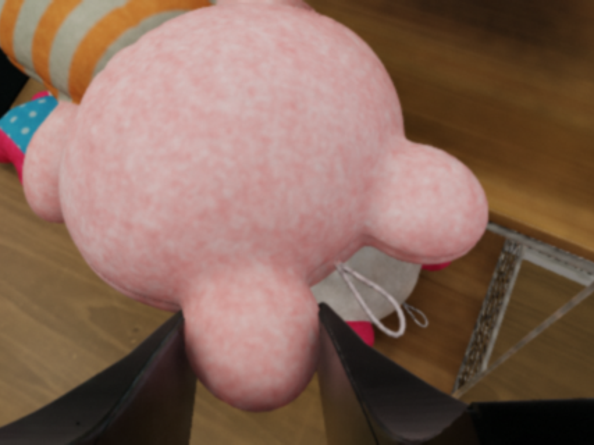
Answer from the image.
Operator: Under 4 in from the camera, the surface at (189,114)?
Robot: No
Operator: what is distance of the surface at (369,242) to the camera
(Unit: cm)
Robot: Maybe 15.2 cm.
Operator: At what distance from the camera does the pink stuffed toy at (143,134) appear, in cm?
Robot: Its depth is about 12.7 cm.
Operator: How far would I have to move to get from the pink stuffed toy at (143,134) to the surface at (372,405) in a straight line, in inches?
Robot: 3.4 in
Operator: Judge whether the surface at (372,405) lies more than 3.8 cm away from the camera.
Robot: Yes
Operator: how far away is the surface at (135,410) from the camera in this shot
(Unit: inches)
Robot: I'd say 3.6 in.
